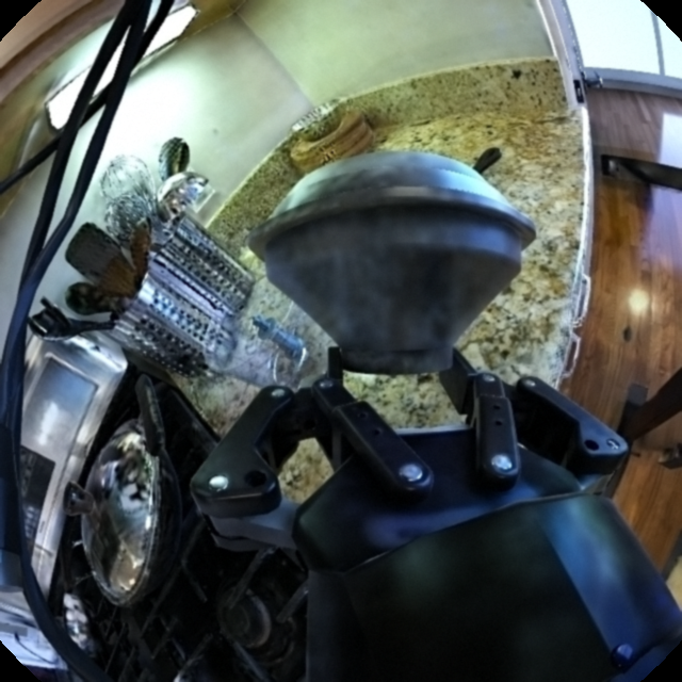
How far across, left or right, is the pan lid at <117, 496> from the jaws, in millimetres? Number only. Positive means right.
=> -284
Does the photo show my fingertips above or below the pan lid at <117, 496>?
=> above
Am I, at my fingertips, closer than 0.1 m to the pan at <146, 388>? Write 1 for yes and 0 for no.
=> 0
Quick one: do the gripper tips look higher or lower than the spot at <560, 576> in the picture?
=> higher
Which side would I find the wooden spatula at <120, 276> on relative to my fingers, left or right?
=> left
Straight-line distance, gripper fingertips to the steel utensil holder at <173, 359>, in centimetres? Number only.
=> 37.2
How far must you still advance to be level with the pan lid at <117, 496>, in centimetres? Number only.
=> 3.0
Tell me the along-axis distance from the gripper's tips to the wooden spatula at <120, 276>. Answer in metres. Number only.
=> 0.229
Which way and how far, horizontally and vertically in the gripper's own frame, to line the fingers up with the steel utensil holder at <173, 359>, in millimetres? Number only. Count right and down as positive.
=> (-272, 109)
